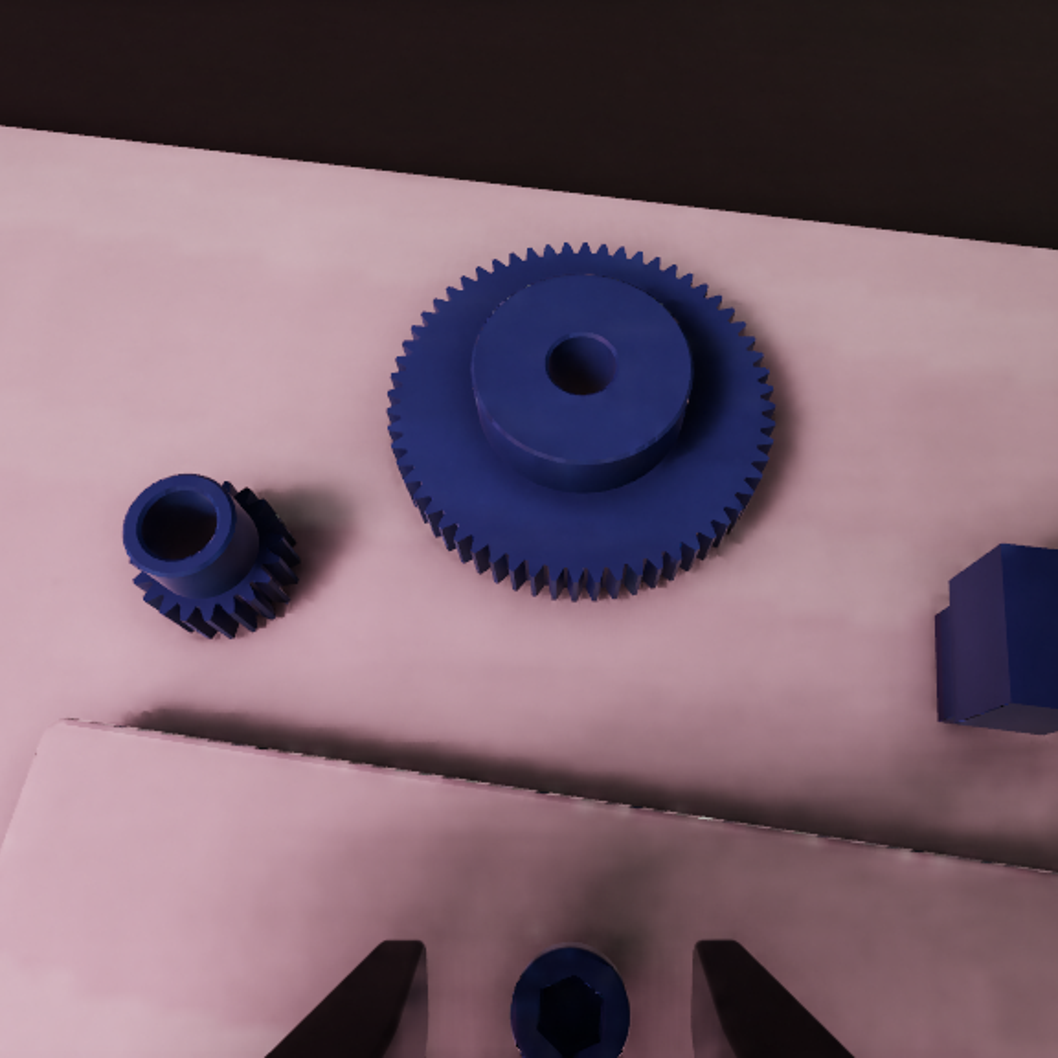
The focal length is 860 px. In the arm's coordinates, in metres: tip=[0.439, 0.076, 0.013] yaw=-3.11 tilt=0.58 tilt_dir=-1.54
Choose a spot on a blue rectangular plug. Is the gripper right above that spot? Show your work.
Blue rectangular plug: at (1020, 625)
Going straight down, the gripper lands at: (559, 978)
Offset right in the image ≈ 0.058 m
Offset up in the image ≈ 0.038 m
Image right, in the arm's axes = (cos(yaw), sin(yaw)) = (cos(-3.11), sin(-3.11)) = (-1.000, -0.032)
Image up, in the arm's axes = (-sin(yaw), cos(yaw)) = (0.032, -1.000)
Move = offset right · image right + offset up · image up = 0.058 · (-1.000, -0.032) + 0.038 · (0.032, -1.000) = (-0.057, -0.040) m
Target = tip + move = (0.439, 0.076) + (-0.057, -0.040) = (0.382, 0.036) m
Distance to move = √((-0.057)² + (-0.040)²) = 0.070 m
Lined up (within 0.02 m)? 0.070 ≥ 0.02, so no
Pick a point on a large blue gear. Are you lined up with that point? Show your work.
Large blue gear: at (643, 405)
Going straight down, the gripper lands at: (559, 978)
Offset right in the image ≈ 0.013 m
Offset up in the image ≈ 0.074 m
Image right, in the arm's axes = (cos(yaw), sin(yaw)) = (cos(-3.11), sin(-3.11)) = (-1.000, -0.032)
Image up, in the arm's axes = (-sin(yaw), cos(yaw)) = (0.032, -1.000)
Move = offset right · image right + offset up · image up = 0.013 · (-1.000, -0.032) + 0.074 · (0.032, -1.000) = (-0.011, -0.074) m
Target = tip + move = (0.439, 0.076) + (-0.011, -0.074) = (0.428, 0.002) m
Distance to move = √((-0.011)² + (-0.074)²) = 0.075 m
Lined up (within 0.02 m)? 0.075 ≥ 0.02, so no
